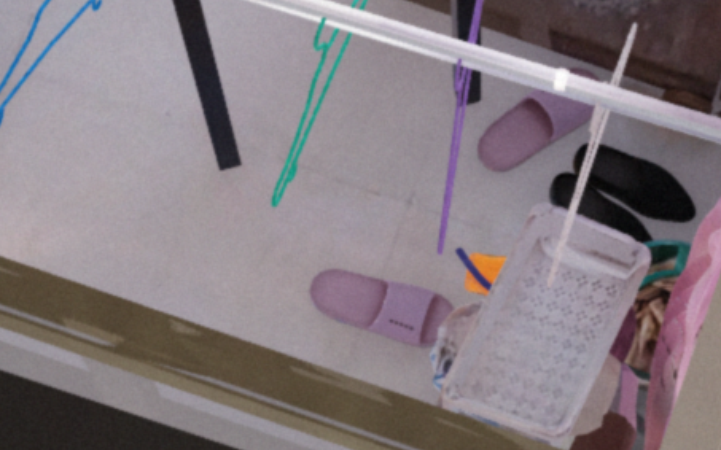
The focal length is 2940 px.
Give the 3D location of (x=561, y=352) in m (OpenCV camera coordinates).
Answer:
(0.294, 0.187, 4.312)

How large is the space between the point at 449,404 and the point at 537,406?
0.13 m

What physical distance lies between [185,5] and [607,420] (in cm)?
99.0

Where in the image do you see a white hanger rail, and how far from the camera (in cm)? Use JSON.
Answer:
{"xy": [347, 16], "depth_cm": 384.0}

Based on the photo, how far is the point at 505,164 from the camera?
5.42 meters

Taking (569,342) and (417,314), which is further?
(417,314)

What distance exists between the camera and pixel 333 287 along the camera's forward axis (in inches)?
211.05

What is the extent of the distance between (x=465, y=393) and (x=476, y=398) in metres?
0.02

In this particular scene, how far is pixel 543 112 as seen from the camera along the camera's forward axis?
544.3cm

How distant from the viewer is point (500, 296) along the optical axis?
433.2 centimetres

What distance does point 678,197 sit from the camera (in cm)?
536.7

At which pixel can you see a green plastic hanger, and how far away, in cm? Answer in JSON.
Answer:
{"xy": [293, 167], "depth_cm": 408.0}

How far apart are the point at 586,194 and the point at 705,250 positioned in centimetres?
111.6

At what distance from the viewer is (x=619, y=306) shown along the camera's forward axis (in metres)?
4.30

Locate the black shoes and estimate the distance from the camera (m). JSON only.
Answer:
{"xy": [615, 180], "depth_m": 5.399}

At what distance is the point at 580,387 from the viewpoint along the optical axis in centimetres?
426.5

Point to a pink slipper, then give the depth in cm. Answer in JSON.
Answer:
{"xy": [358, 299], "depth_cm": 535.2}

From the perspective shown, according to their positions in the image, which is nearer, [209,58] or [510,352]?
[510,352]

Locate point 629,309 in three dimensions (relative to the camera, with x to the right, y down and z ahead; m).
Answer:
(0.408, 0.128, 4.463)

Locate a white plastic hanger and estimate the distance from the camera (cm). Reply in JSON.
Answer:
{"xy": [561, 245], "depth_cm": 395.9}

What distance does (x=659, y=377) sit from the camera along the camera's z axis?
4.52 meters

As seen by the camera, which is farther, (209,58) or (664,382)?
(209,58)
